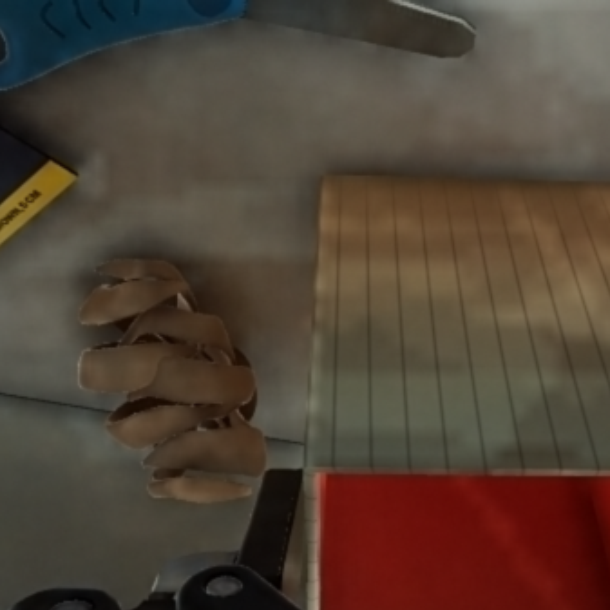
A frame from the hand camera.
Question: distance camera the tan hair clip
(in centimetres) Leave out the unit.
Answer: 19.3

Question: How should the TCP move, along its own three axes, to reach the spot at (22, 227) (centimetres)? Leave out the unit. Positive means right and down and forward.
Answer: (-11.4, -4.6, +4.8)

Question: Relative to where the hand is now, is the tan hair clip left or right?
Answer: left

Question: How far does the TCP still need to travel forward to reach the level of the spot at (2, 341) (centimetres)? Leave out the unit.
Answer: 6.2

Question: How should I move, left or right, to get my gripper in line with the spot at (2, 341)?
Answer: left

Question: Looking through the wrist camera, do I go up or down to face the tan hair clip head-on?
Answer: up

